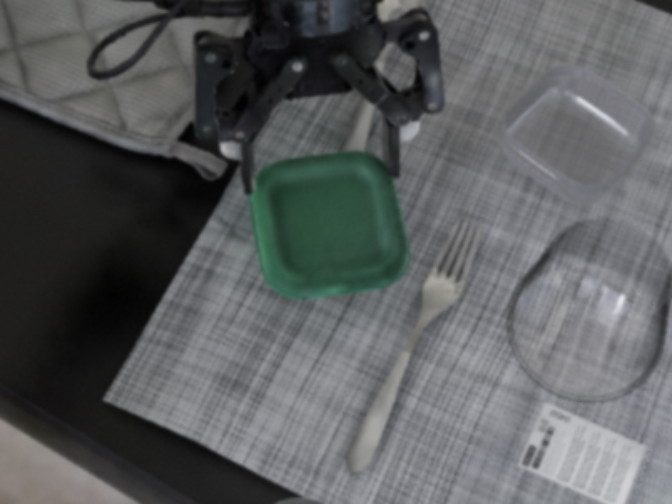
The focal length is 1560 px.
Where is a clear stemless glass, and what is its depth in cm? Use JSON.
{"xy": [582, 287], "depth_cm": 95.1}
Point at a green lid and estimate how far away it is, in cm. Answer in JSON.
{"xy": [345, 241], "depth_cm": 93.3}
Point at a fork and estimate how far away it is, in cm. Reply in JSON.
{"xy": [442, 294], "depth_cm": 96.8}
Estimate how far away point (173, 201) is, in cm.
101.4
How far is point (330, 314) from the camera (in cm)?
96.4
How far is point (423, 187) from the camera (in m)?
1.019
